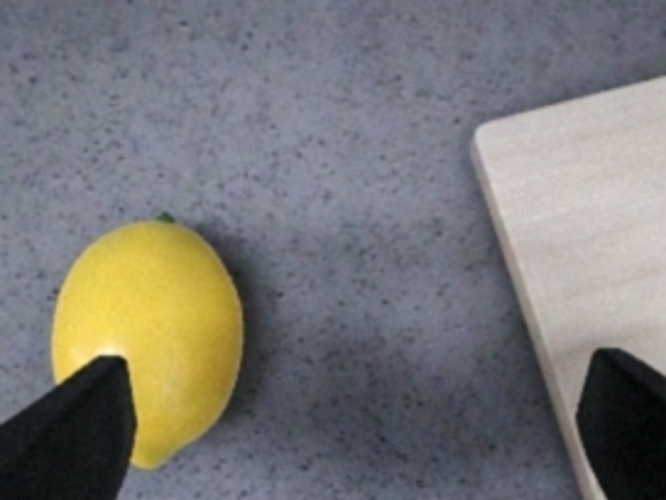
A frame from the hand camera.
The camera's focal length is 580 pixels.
The spot at (270,425) has a depth from the camera of 23 cm.
The spot at (94,469) has a depth from the camera of 10 cm.
The spot at (6,332) has a depth from the camera of 25 cm.
The spot at (417,398) has a depth from the camera of 23 cm.
The spot at (287,189) has a depth from the camera of 26 cm.
The spot at (542,435) has a depth from the camera of 23 cm.
The spot at (476,412) has a depth from the camera of 23 cm.
